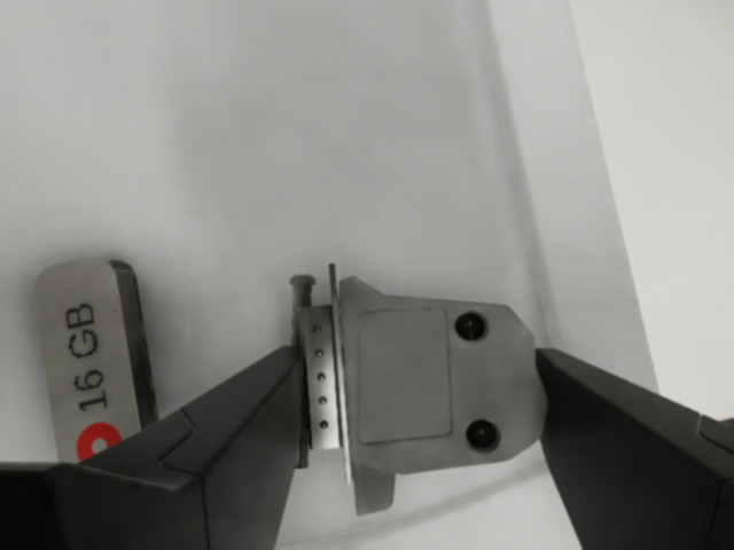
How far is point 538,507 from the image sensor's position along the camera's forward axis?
0.125 m

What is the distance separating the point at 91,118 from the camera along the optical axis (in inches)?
5.13

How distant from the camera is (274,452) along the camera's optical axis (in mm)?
84

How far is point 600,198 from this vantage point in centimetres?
13.1

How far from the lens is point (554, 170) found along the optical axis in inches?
5.15

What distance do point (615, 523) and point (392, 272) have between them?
69mm

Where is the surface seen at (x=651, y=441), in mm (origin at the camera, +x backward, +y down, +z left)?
(-69, 20, -35)

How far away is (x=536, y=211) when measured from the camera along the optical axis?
0.427 feet

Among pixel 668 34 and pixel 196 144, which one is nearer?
pixel 196 144

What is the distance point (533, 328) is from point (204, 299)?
7.6 centimetres

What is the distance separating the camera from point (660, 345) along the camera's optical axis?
12.01 inches

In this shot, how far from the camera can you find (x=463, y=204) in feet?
0.434

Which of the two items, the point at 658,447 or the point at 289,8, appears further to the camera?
the point at 289,8

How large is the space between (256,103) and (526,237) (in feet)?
0.231

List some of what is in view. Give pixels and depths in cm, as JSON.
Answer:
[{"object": "grey plug", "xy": [468, 397], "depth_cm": 9.8}]

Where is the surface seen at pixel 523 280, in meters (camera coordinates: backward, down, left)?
(-0.132, 0.001, -0.036)

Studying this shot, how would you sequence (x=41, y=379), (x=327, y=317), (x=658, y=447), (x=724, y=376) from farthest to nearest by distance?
(x=724, y=376) → (x=41, y=379) → (x=327, y=317) → (x=658, y=447)

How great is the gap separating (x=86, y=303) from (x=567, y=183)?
10.8cm
